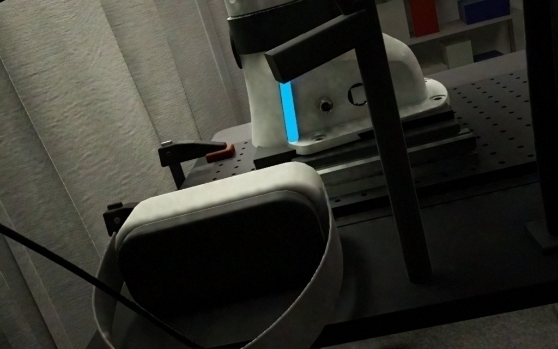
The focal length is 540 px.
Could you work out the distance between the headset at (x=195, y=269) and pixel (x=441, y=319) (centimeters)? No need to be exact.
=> Best guess: 18 cm.
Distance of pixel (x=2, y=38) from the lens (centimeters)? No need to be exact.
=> Its depth is about 127 cm.
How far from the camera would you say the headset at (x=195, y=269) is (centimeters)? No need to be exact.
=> The camera is 41 cm from the headset at (x=195, y=269).
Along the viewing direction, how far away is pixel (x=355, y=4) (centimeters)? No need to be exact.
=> Around 31 cm.
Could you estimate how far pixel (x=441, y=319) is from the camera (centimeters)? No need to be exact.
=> Close to 35 cm.
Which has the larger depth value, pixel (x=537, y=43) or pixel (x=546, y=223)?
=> pixel (x=546, y=223)
